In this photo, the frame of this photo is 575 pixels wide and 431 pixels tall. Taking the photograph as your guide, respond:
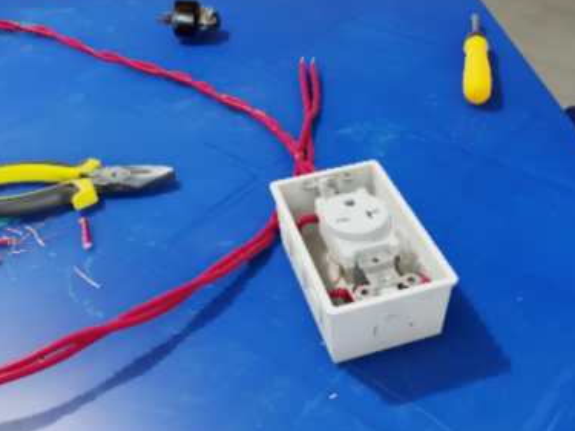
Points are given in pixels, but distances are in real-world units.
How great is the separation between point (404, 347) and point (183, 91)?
32.9cm

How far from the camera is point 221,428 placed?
1.084ft

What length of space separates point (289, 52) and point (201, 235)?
26.3cm

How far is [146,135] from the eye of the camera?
21.23 inches

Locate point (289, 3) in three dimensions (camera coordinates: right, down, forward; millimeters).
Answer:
(2, -228, 728)

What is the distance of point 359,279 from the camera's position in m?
0.360

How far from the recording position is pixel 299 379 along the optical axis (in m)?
0.349

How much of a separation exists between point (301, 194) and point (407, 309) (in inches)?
4.22

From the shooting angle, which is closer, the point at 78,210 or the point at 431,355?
the point at 431,355

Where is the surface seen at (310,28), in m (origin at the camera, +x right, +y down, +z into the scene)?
(0.023, -0.188, 0.677)

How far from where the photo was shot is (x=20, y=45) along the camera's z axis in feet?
2.245

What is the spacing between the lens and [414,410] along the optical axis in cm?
33.0

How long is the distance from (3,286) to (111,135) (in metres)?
0.167

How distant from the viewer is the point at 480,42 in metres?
0.588

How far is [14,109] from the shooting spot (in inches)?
23.00

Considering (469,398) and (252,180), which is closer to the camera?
(469,398)

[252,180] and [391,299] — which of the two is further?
[252,180]
